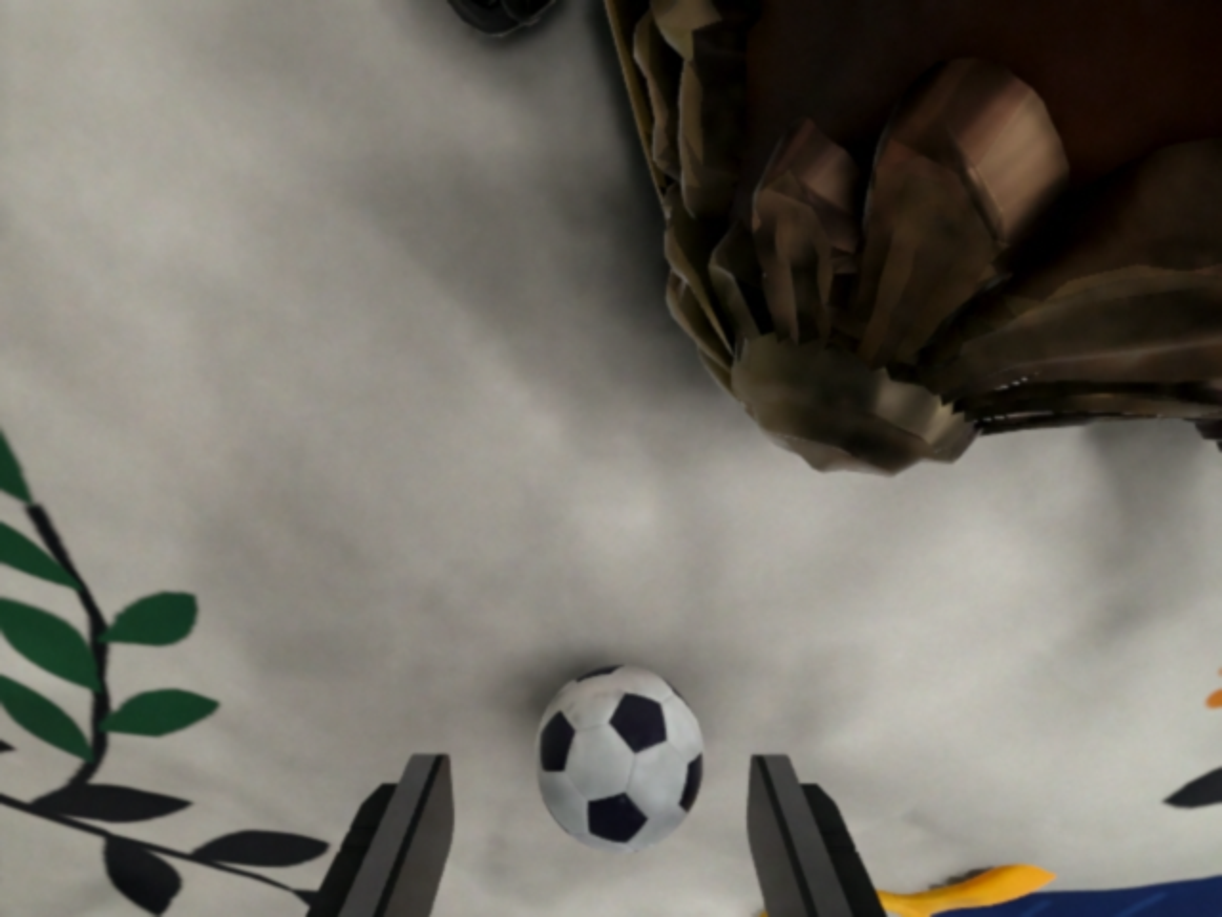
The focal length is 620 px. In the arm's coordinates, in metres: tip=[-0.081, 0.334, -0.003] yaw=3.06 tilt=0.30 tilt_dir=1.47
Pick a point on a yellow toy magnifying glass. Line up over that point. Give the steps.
Yellow toy magnifying glass: at (991, 887)
Going straight down, the gripper lands at: (602, 699)
Offset right in the picture ≈ 0.117 m
Offset up in the picture ≈ -0.082 m
Picture right, in the arm's axes = (cos(yaw), sin(yaw)) = (cos(3.06), sin(3.06)) = (-0.997, 0.082)
Picture up, in the arm's axes = (-sin(yaw), cos(yaw)) = (-0.082, -0.997)
Move = offset right * picture right + offset up * picture up = 0.117 * (-0.997, 0.082) + (-0.082) * (-0.082, -0.997) = (-0.110, 0.091) m
Goal = tip + move = (-0.081, 0.334) + (-0.110, 0.091) = (-0.191, 0.425) m
Length of the move = sqrt((-0.110)^2 + 0.091^2) = 0.143 m
Lined up to begin with (within 0.02 m)? 0.143 >= 0.02, so no
